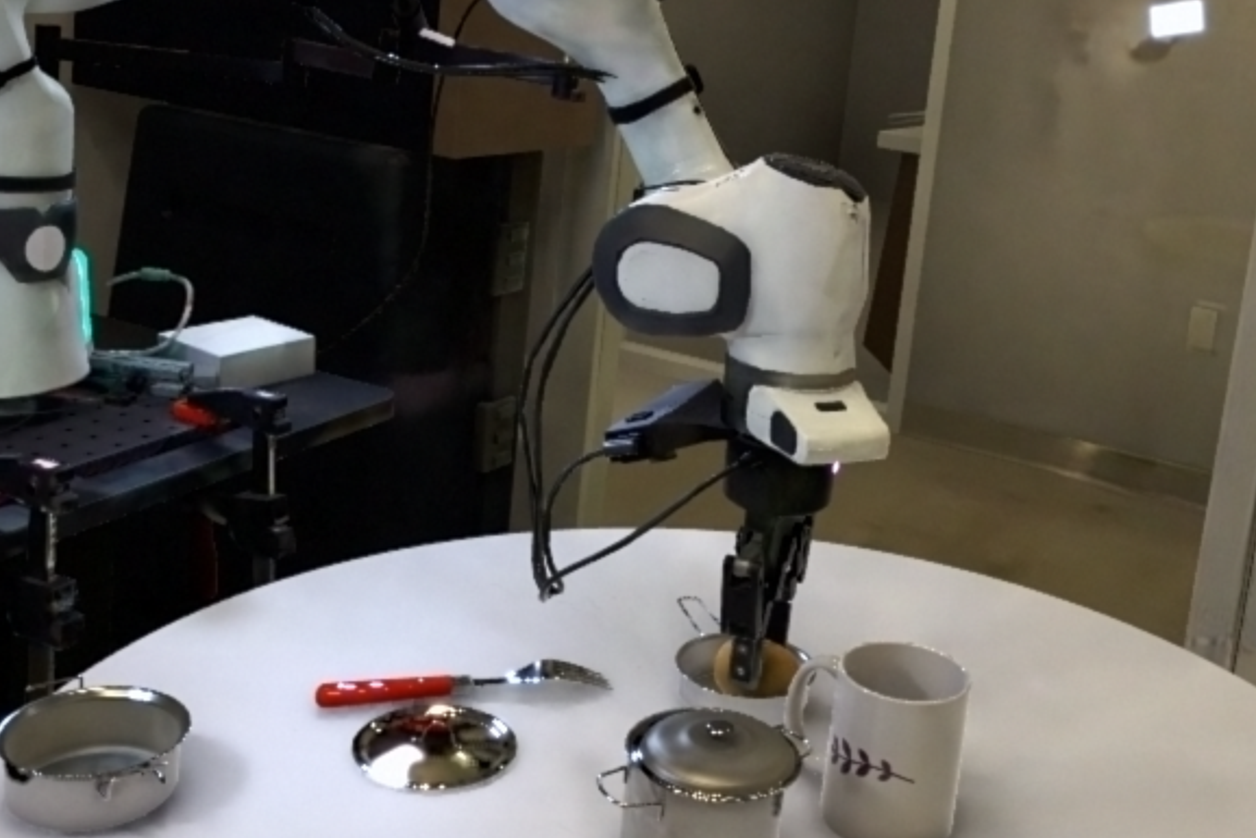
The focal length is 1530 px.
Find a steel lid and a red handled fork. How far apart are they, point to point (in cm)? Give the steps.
Steel lid: pixel (419, 747), depth ~ 94.7 cm
Red handled fork: pixel (325, 695), depth ~ 98.1 cm
Gap across the image ~ 7.3 cm
Depth gap = 98.1 - 94.7 = 3.4 cm
Straight-line distance = sqrt(gap across the image**2 + depth gap**2) = sqrt(7.3**2 + 3.4**2) = 8.1 cm
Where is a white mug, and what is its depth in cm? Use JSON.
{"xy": [915, 688], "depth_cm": 96.6}
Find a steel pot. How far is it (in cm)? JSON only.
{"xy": [79, 734], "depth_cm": 90.1}
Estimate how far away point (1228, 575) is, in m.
2.080
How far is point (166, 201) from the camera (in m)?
2.251
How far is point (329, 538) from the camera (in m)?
2.177
